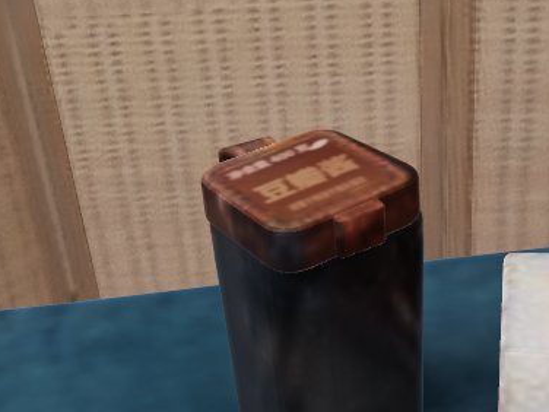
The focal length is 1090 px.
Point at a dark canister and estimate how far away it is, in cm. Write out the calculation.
Position in the image: (289, 228)
Opposite edges: (206, 215), (418, 184)
Size in the image = √((418 - 206)² + (215 - 184)²) = 214 px
Real size ≈ 6.8 cm
Depth = focal length · real size / size in the image = 1090 · 6.8 / 214 = 34.6 cm
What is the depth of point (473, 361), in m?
0.458
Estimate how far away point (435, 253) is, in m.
1.362
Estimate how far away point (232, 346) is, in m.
0.382
